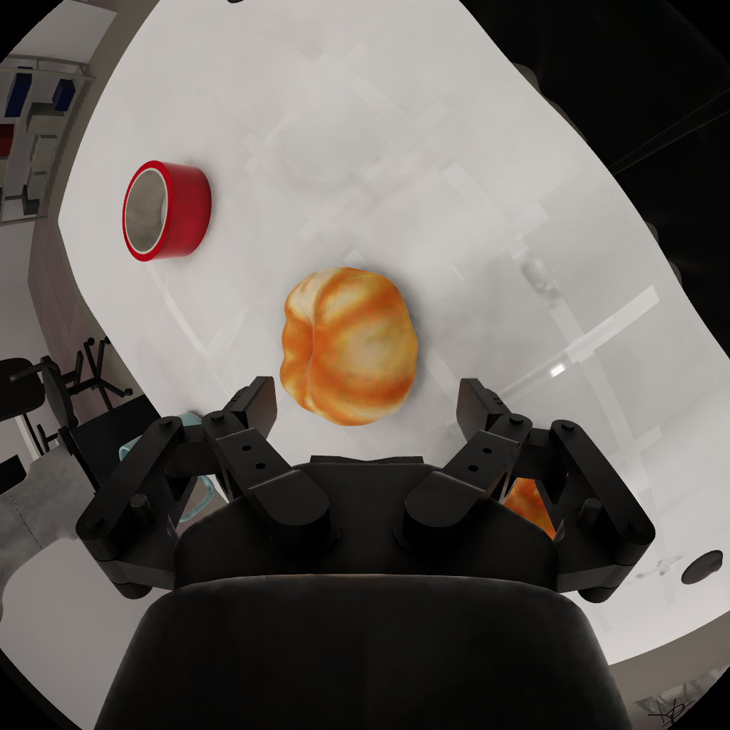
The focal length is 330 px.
Please tell me the depth of the red tape located at (146, 194) as seen from the camera. Give it in centimetres. Reply in plain English. -> From where the picture was taken, the red tape located at (146, 194) is about 24.5 cm away.
depth check: point (439, 421) beyond point (552, 284)? Return a boolean. -> true
What depth does the camera see point (342, 63) at (centimetres)? Reply in plain English. -> The z-distance from the camera to point (342, 63) is 17.1 cm.
Along the viewing direction, how far away is point (159, 514) (centimetres)? Reply in plain English. -> Point (159, 514) is at a depth of 6.6 cm.
From this vantage point, how far off is point (668, 321) (centimetres)? Reply in plain English. -> As far as I can tell, point (668, 321) is 14.9 cm from the camera.
What's the distance between point (273, 175) and the red tape located at (146, 194) (centimetres)? Reply in plain English. -> A string stretched from point (273, 175) to the red tape located at (146, 194) would measure 15.2 cm.
Let me check the distance from point (439, 421) to point (552, 284). Give it in centimetres. Reply in plain English. -> The distance separating point (439, 421) and point (552, 284) is roughly 12.5 cm.
In terms of distance from the camera, by what margin does point (273, 175) exceed point (374, 68) (centimetres)? Reply in plain English. -> Depth-wise, point (273, 175) exceeds point (374, 68) by 5.5 cm.
